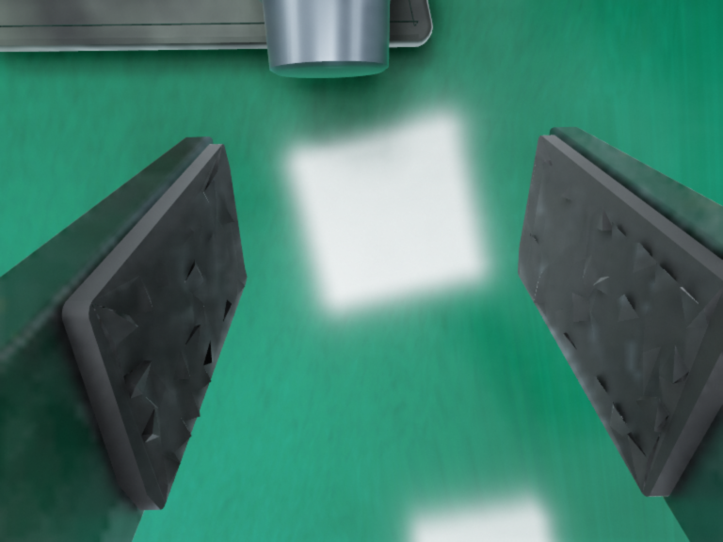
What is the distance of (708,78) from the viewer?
0.146m

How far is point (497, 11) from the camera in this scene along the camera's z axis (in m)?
0.140

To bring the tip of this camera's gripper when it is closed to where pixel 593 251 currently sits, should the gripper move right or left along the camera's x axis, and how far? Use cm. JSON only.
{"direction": "right", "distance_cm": 2.3}

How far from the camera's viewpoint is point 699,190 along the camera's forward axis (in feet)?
0.509

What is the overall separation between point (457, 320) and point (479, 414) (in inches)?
1.50

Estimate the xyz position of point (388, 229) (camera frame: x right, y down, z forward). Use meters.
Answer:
(0.009, -0.014, 0.158)

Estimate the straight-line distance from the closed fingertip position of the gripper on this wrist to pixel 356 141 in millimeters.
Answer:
78

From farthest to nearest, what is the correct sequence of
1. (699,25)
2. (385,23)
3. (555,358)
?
(555,358) → (699,25) → (385,23)

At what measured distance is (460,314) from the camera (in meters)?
0.167

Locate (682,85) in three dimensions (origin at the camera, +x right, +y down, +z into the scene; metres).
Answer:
(0.096, -0.055, 0.146)

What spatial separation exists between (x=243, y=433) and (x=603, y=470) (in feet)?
0.445

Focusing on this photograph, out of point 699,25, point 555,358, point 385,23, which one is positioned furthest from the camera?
point 555,358

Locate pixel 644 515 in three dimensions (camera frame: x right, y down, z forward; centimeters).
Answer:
(11.0, 9.5, 19.1)

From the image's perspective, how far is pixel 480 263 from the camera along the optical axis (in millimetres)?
162

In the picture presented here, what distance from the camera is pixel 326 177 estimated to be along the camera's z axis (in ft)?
0.504

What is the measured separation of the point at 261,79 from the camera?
145 millimetres

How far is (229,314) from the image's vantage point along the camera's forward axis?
70 mm

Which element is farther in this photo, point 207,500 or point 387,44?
point 207,500

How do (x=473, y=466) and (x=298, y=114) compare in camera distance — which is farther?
(x=473, y=466)

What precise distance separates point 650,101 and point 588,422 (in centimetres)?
11.1

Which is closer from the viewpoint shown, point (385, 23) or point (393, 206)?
point (385, 23)

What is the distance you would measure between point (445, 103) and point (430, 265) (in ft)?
0.167

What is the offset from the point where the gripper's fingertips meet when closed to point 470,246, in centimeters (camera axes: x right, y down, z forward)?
(3.2, 0.1, 8.1)

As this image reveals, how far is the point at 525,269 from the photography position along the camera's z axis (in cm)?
7.9

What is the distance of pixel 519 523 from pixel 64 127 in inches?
8.36

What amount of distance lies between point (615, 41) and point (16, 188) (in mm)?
187

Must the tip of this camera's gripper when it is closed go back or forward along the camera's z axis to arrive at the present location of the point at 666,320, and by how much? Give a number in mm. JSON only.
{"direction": "back", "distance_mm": 36}
